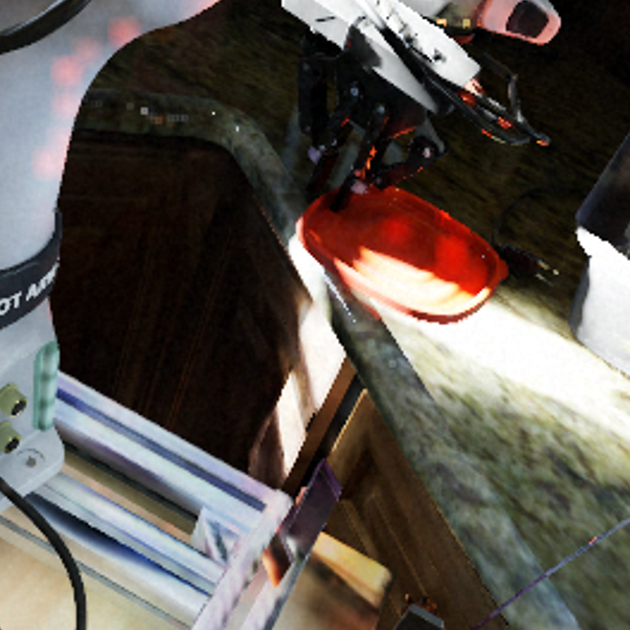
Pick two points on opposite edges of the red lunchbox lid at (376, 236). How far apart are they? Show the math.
Real size ≈ 16.0 cm
Edge pixels: (317, 199), (486, 305)
Apparent size = √((486 - 317)² + (305 - 199)²) = 199 px
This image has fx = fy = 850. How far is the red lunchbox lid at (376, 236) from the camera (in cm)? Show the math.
Depth = focal length · real size / apparent size = 850 · 16.0 / 199 = 68.3 cm
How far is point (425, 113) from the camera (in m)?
0.624
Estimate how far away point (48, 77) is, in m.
0.339
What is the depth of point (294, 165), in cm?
75.0
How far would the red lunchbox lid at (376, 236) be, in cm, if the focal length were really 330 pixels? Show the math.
Depth = focal length · real size / apparent size = 330 · 16.0 / 199 = 26.5 cm
